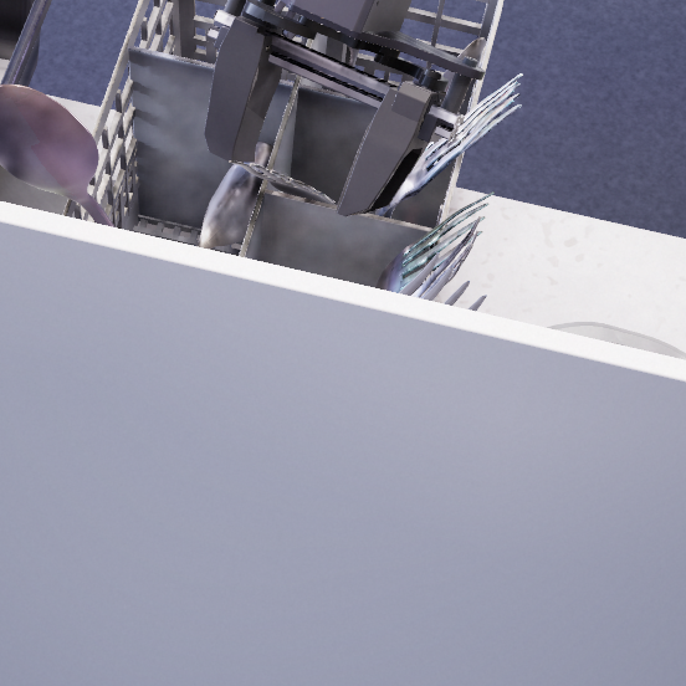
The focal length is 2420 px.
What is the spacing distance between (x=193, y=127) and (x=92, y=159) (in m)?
0.11

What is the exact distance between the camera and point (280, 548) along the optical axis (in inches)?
21.01

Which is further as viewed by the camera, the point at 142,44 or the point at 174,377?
the point at 142,44

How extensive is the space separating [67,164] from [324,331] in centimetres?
44.6

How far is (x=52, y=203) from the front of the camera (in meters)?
1.09

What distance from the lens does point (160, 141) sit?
1007mm

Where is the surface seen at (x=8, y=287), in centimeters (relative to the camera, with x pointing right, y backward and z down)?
(-6.6, -47.5, -1.1)

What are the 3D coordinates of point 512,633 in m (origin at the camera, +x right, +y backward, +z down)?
(0.038, -0.538, 0.064)

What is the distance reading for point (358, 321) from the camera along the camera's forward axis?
45.3cm

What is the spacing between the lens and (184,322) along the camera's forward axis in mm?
468

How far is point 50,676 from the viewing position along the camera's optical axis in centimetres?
62.3

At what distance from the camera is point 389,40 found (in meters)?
0.86

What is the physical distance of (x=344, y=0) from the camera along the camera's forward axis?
0.84 m

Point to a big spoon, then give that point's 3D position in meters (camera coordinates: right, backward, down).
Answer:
(57, 148), at (-0.104, -0.881, -0.071)

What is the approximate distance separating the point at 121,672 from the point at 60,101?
0.53 m

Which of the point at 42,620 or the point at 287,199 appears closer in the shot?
the point at 42,620

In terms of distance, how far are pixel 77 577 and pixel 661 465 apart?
6.51 inches

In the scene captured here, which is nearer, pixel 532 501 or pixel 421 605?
pixel 532 501
